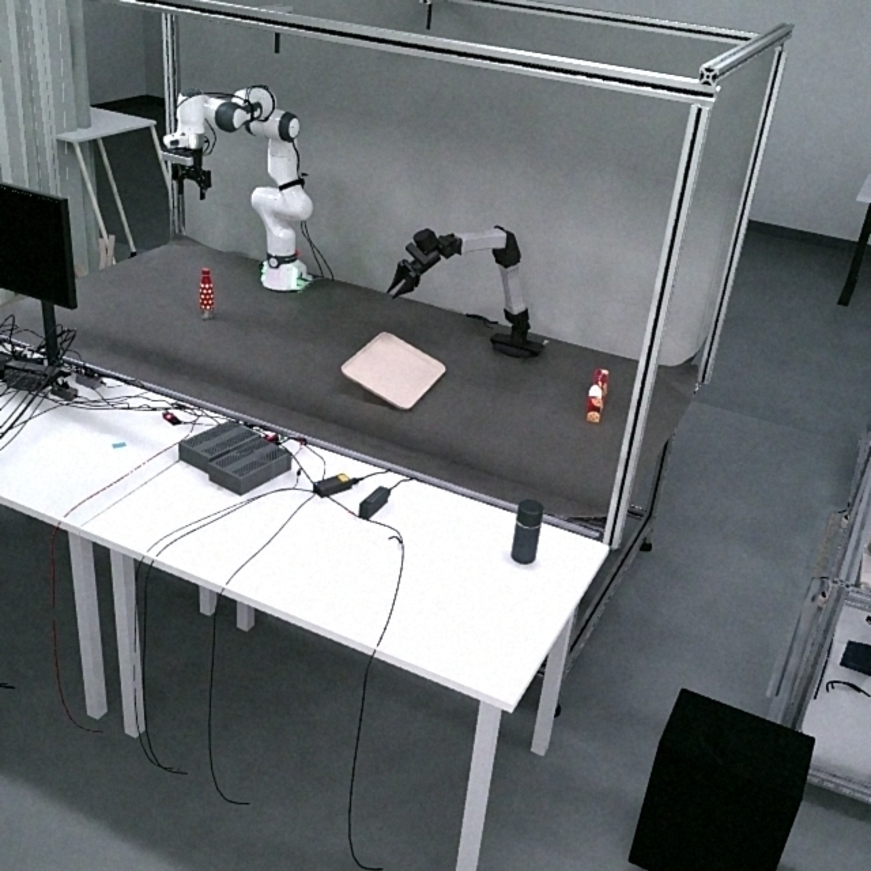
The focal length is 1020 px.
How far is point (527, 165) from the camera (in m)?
3.693
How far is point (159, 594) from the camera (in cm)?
355.1
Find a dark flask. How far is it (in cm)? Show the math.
Position in the image: (531, 520)
Opposite edges: (522, 564), (532, 499)
Span in pixels = sqrt((532 - 522)^2 + (564 - 499)^2) = 66 px
Actual span: about 17.3 cm
Distance = focal length * actual span / span in pixels = 1020 * 17.3 / 66 = 267.4 cm
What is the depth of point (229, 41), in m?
4.040
